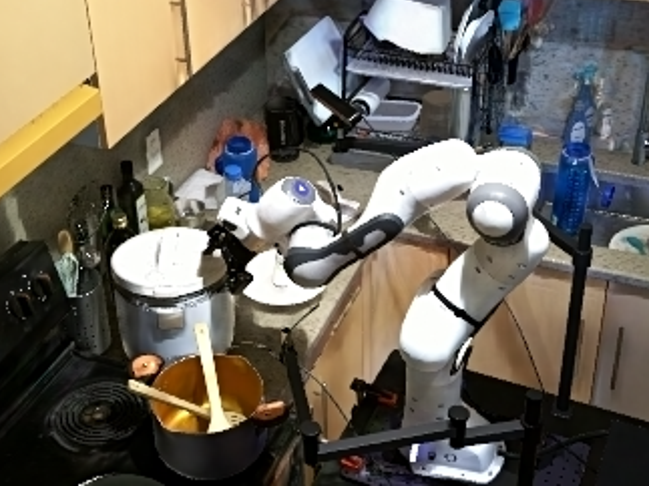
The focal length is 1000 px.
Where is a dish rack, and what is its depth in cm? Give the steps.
Pixel: (410, 67)
Edge pixels: (341, 72), (504, 87)
Apparent size = sqrt((504 - 341)**2 + (87 - 72)**2) = 164 px
Actual size ~ 47.8 cm
Depth = focal length * actual size / apparent size = 1000 * 47.8 / 164 = 291.5 cm
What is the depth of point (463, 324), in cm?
186.0
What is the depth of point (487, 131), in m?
3.125
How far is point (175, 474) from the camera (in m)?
1.950
